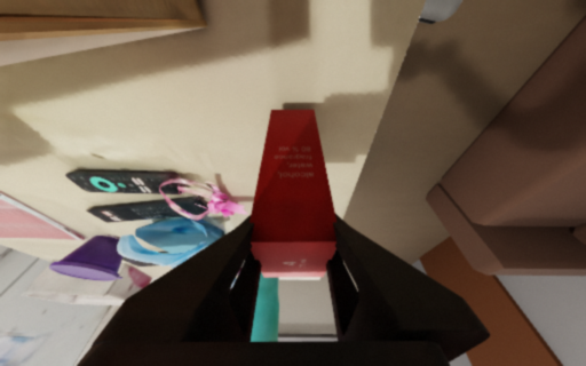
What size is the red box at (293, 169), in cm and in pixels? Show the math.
True size ≈ 13.9 cm
Edge pixels: (293, 109), (293, 276)
Apparent size = 276 - 109 = 167 px
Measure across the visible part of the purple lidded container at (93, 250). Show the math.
True size ≈ 7.3 cm
Edge pixels: (90, 264), (97, 235)
Apparent size = sqrt((97 - 90)^2 + (264 - 235)^2) = 30 px
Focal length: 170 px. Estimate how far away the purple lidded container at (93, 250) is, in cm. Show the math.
Depth = focal length * true size / apparent size = 170 * 7.3 / 30 = 41.4 cm
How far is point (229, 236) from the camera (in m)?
0.069
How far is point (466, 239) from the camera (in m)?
1.122
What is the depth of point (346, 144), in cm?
22.6
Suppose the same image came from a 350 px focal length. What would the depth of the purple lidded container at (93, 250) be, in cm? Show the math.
Depth = focal length * true size / apparent size = 350 * 7.3 / 30 = 85.2 cm
